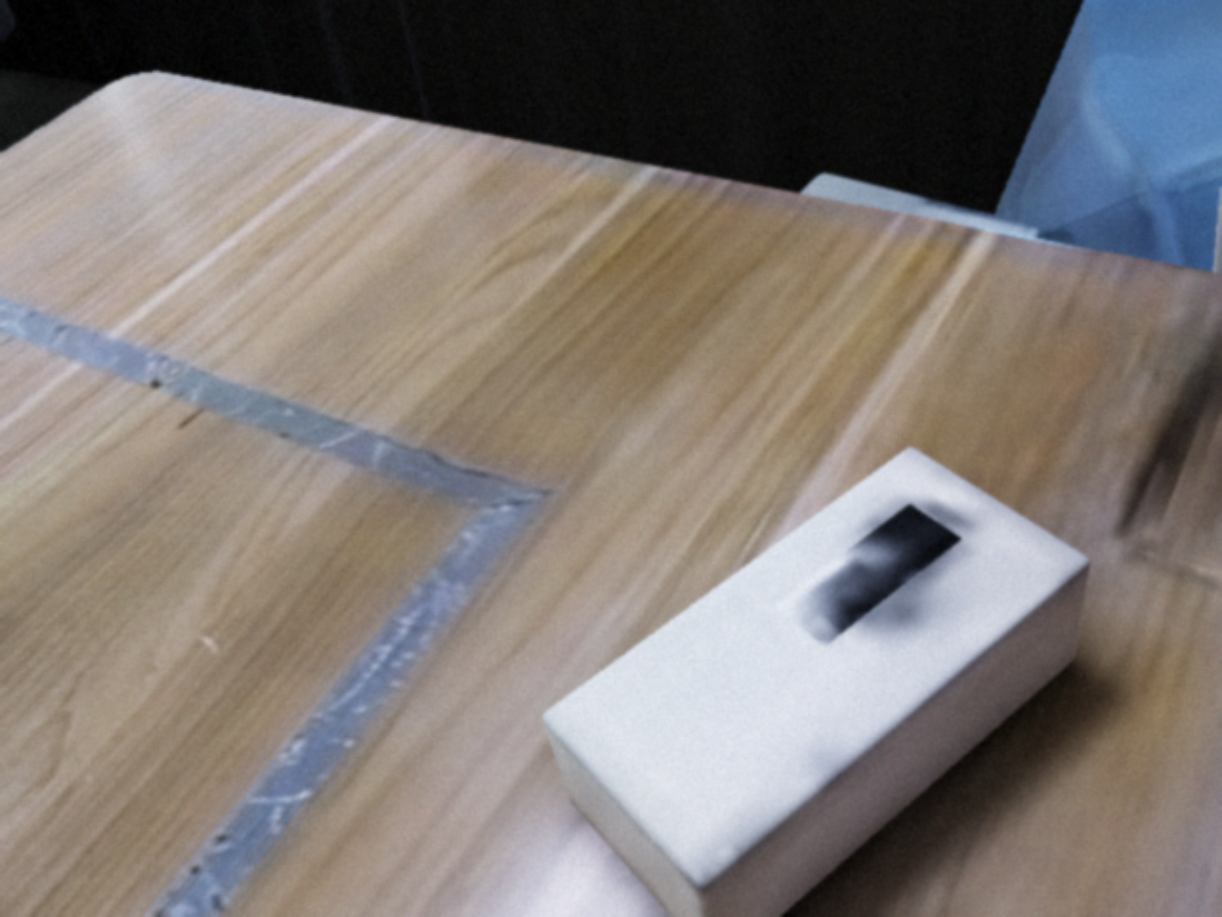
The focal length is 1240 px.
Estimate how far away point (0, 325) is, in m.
0.59
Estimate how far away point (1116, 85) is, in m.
1.37
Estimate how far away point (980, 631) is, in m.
0.33
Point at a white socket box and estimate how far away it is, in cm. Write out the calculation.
Position in the image: (919, 648)
Edges: (616, 854), (1011, 510)
Span in pixels = sqrt((1011 - 616)^2 + (854 - 510)^2) = 524 px
Real span: about 14.6 cm
Depth = focal length * real span / span in pixels = 1240 * 14.6 / 524 = 34.5 cm
